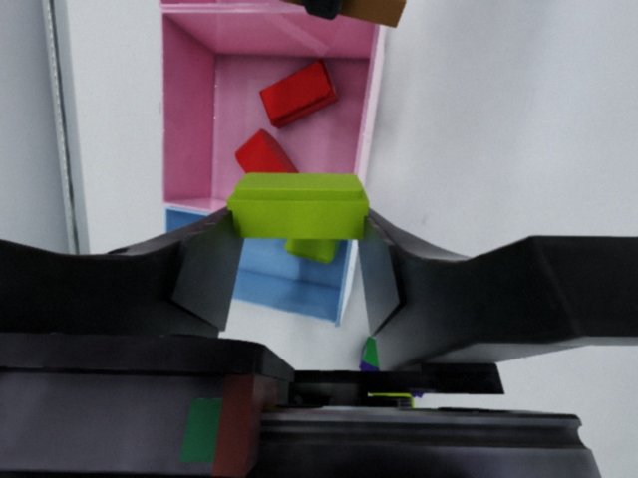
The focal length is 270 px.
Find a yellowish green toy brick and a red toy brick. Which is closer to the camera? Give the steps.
Yellowish green toy brick: pixel (330, 215), depth ≈ 12.5 cm
Red toy brick: pixel (281, 107), depth ≈ 24.5 cm
Comparison: 12.5 < 24.5
Answer: yellowish green toy brick
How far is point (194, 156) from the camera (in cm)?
26.8
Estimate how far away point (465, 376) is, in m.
0.071
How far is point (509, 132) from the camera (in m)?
0.232
